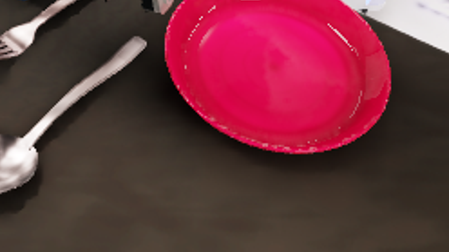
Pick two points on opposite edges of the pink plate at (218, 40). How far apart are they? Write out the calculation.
Actual span: about 18.5 cm
Edge pixels: (168, 27), (387, 100)
Apparent span = sqrt((387 - 168)^2 + (100 - 27)^2) = 231 px
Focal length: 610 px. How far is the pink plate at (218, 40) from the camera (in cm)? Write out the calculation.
Distance from the camera = focal length * actual span / apparent span = 610 * 18.5 / 231 = 48.9 cm
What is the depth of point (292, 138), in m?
0.464
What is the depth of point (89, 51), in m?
0.492
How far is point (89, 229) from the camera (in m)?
0.396
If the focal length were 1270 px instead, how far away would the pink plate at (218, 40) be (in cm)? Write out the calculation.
Distance from the camera = focal length * actual span / apparent span = 1270 * 18.5 / 231 = 101.7 cm
